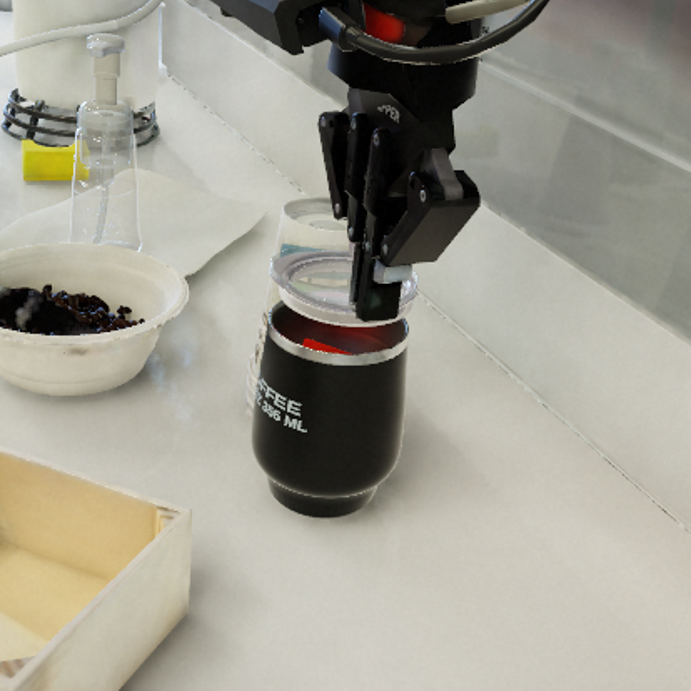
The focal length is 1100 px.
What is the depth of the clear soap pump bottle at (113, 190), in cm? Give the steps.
Physical size ≈ 5.3 cm
Edges: (71, 189), (138, 192)
Apparent size = sqrt((138 - 71)^2 + (192 - 189)^2) = 67 px
Distance from the camera = focal length * physical size / apparent size = 1100 * 5.3 / 67 = 87.0 cm
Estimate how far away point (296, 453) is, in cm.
61.1
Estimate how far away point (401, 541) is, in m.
0.63
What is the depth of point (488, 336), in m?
0.87
